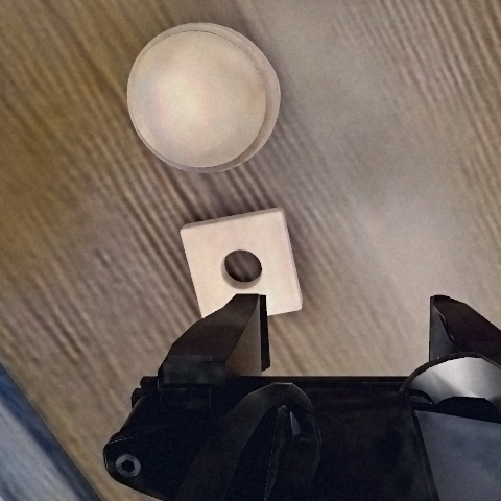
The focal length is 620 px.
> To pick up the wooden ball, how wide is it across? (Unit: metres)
0.039
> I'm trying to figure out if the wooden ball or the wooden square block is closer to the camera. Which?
wooden ball
